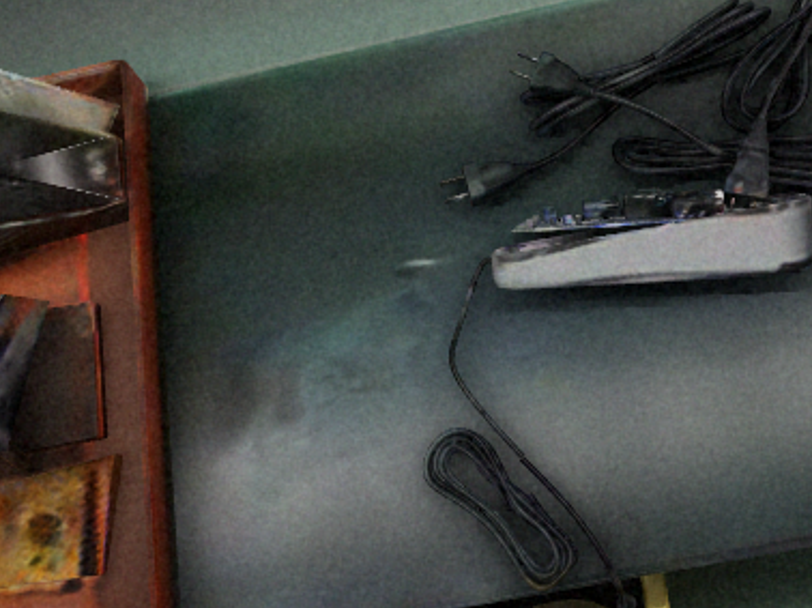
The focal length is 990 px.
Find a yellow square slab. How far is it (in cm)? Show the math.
Pixel: (54, 508)
Endpoints: (47, 473), (60, 579)
Apparent size = sqrt((60 - 47)^2 + (579 - 473)^2) = 107 px
Physical size ≈ 6.6 cm
Depth = focal length * physical size / apparent size = 990 * 6.6 / 107 = 61.1 cm
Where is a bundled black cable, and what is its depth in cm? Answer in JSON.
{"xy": [808, 7], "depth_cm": 63.2}
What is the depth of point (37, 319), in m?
0.62
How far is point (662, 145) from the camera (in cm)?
64.8
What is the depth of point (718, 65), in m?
0.65
